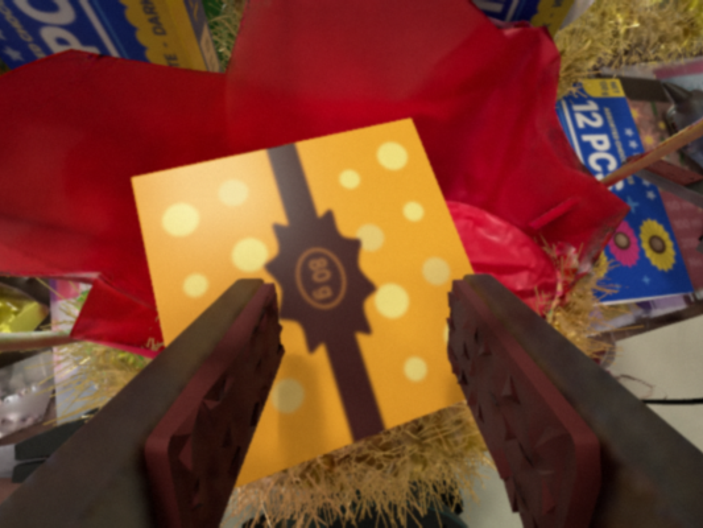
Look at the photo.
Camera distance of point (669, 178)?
Approximately 0.221 meters.
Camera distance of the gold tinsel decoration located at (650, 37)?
Approximately 0.295 meters.
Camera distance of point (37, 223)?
Approximately 0.140 meters.
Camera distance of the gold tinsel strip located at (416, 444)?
Approximately 0.177 meters.
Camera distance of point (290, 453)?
Approximately 0.084 meters.
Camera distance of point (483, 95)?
Approximately 0.221 meters.
